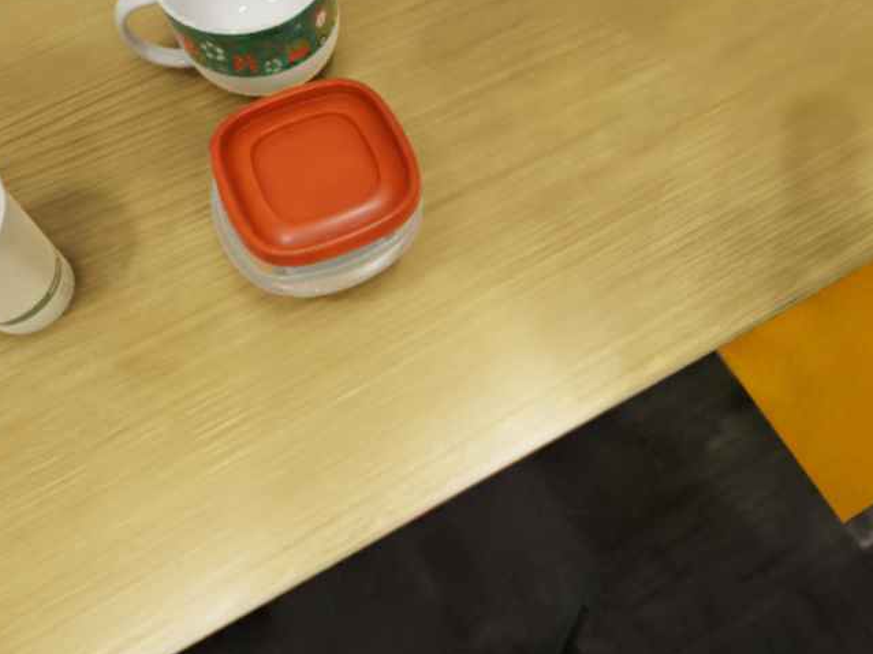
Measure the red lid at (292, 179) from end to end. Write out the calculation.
Physical size ≈ 11.2 cm
Endpoints: (224, 207), (406, 135)
Size in the image = √((406 - 224)² + (207 - 135)²) = 196 px
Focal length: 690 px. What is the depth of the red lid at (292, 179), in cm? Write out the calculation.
Distance from the camera = focal length · physical size / size in the image = 690 · 11.2 / 196 = 39.4 cm
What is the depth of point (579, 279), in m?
0.470
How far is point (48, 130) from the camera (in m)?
0.515
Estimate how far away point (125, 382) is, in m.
0.446
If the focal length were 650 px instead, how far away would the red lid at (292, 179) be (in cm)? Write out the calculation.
Distance from the camera = focal length · physical size / size in the image = 650 · 11.2 / 196 = 37.1 cm
